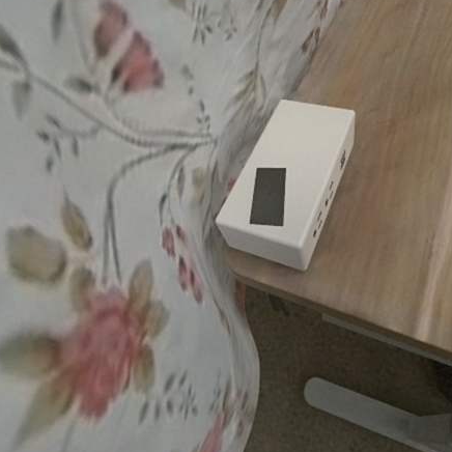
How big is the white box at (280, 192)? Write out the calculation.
Physical span ≈ 14.2 cm
Endpoints: (257, 255), (313, 104)
Span in pixels = √((313 − 257)² + (255 − 104)²) = 161 px
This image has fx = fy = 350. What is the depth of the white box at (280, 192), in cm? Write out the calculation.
Depth = focal length × physical span ÷ span in pixels = 350 × 14.2 ÷ 161 = 30.9 cm
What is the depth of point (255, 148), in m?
0.299
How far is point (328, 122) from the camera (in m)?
0.300
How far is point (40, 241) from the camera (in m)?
0.131
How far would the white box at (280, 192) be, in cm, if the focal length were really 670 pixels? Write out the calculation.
Depth = focal length × physical span ÷ span in pixels = 670 × 14.2 ÷ 161 = 59.1 cm
